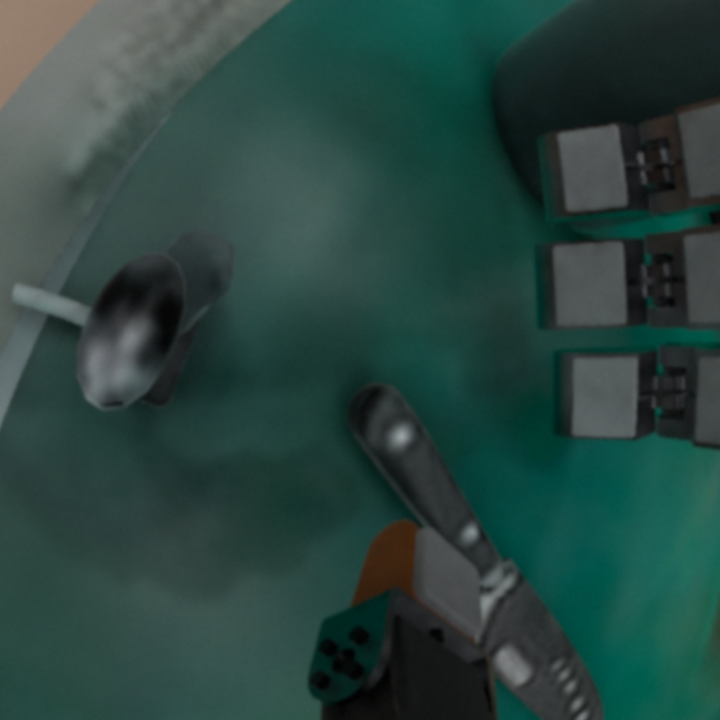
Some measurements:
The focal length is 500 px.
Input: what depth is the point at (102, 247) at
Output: Looks like 5.4 in.
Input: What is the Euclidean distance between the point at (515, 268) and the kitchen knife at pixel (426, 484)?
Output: It's about 4.2 in.
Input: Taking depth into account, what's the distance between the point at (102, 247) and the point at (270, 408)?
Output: Just about 2.9 in.
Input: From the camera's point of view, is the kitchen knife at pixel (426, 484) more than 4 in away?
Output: yep
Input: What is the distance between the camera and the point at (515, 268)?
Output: About 8.5 in.
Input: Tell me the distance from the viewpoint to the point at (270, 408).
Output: 6.3 in from the camera.
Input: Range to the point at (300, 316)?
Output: Somewhere near 6.5 in.
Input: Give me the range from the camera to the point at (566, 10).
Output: Estimated at 6.8 in.
